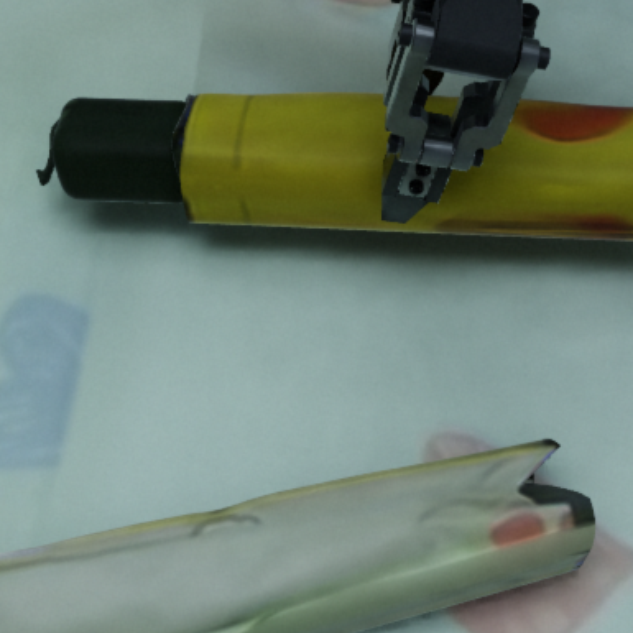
[INFO] farther target (the black umbrella at (122, 135), the cream sleeve at (36, 612)): The black umbrella.
[INFO] point (342, 622) ↔ point (395, 477) distance: 4.9 centimeters.
[INFO] point (464, 165) distance from viewpoint: 38.2 centimeters.
[INFO] foreground pick, point (403, 416) vs point (342, 622): Point (342, 622).
[INFO] point-to-point distance the black umbrella at (122, 135)–the yellow sleeve at (265, 137): 5.4 centimeters.
[INFO] camera distance difference the yellow sleeve at (265, 137) vs point (383, 540): 6.1 centimeters.
[INFO] estimated depth of point (349, 158): 43.0 centimeters.
[INFO] distance camera to point (229, 525): 37.8 centimeters.
